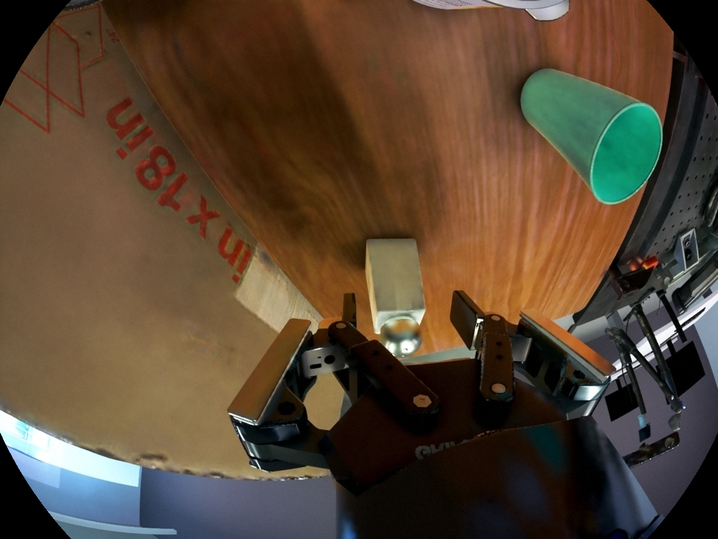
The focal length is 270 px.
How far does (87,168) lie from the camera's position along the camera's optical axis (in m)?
0.09

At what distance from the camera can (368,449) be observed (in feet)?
0.20

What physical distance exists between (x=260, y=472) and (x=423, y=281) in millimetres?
224

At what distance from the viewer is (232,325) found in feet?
0.62

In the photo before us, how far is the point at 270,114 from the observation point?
11.7 cm

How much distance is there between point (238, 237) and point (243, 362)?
0.10 metres

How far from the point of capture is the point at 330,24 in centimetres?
8.5

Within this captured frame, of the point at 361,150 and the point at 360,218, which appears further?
the point at 360,218

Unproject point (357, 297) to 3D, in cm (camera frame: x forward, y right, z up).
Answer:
(24.3, -0.1, -2.5)

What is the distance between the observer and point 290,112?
118 millimetres

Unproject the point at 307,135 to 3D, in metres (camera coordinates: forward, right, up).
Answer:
(0.128, -0.027, 0.070)

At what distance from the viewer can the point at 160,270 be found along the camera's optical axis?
134 mm

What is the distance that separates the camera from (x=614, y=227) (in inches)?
7.07

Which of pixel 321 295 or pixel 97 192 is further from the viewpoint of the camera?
pixel 321 295

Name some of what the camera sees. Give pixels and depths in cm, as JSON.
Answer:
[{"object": "block", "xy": [387, 296], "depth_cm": 15.9}, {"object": "green cup", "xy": [560, 105], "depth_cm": 7.8}, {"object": "black orange clamp", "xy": [633, 282], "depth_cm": 21.0}]

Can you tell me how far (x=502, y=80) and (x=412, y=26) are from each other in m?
0.05

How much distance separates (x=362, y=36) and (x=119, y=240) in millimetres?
162

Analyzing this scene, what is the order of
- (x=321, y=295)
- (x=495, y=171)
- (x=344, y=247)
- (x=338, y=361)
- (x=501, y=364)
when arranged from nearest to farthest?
(x=501, y=364)
(x=338, y=361)
(x=495, y=171)
(x=344, y=247)
(x=321, y=295)
